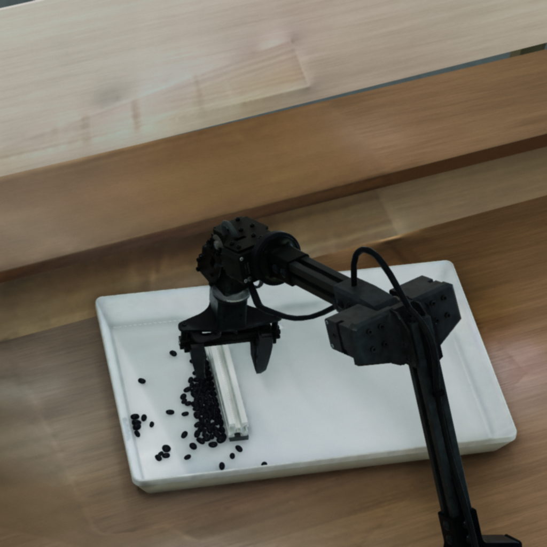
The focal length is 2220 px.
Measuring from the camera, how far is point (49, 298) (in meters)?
2.293

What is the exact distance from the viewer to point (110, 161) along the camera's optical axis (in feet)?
7.579

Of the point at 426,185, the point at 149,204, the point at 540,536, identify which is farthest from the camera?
the point at 426,185

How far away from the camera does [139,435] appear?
2.189m

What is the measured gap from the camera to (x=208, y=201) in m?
2.284

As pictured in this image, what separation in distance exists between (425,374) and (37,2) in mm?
667

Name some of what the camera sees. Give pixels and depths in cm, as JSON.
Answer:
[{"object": "silver aluminium profile bar", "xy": [225, 377], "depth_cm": 223.0}]

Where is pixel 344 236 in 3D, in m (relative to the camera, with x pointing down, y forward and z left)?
(-0.040, 2.407, -0.077)

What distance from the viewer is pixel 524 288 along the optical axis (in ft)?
7.805

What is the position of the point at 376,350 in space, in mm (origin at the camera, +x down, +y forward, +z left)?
(63, 1837, -85)

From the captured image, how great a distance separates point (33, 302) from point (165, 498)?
0.913 ft

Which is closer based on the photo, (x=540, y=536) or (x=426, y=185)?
(x=540, y=536)

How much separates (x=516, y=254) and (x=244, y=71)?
0.355 metres

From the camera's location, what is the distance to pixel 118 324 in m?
2.301

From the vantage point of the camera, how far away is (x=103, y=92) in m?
2.338

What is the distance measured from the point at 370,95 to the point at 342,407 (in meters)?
0.376

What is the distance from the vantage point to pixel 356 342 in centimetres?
183.1

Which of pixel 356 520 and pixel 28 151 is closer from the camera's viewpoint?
pixel 356 520
